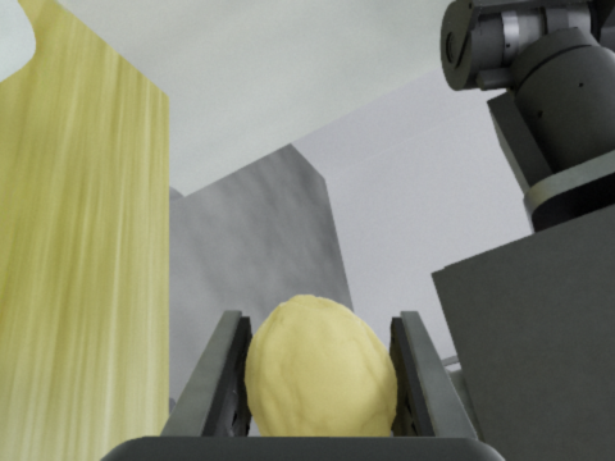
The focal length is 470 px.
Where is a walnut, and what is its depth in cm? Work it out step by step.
Pixel: (309, 338)
Endpoints: (246, 365), (393, 365)
Apparent size = 393 - 246 = 147 px
Actual size ≈ 2.9 cm
Distance = focal length · actual size / apparent size = 470 · 2.9 / 147 = 9.3 cm
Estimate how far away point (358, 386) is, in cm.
8.6
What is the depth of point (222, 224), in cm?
201.6
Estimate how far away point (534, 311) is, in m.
0.285
